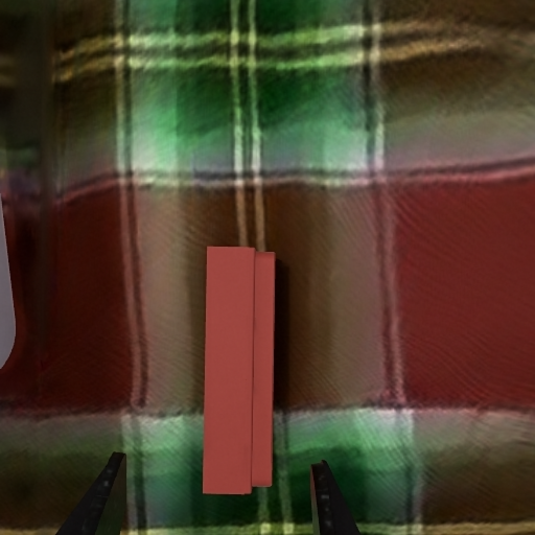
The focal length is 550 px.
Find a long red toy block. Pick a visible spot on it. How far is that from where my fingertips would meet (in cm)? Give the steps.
Where the fingertips would meet: at (220, 462), depth: about 12.8 cm
Long red toy block: at (237, 420), depth: about 14.9 cm
Ahead = object depth - fingertip depth = 14.9 - 12.8 = 2.1 cm
Right of the fingertips: about 0.3 cm
Down from the fingertips: about -0.4 cm
Straight-line distance = sqrt(ahead^2 + right^2 + down^2) = sqrt(2.1^2 + 0.3^2 + (-0.4)^2) = 2.2 cm
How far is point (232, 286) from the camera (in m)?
0.150
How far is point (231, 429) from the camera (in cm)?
14.9
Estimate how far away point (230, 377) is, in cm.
15.0
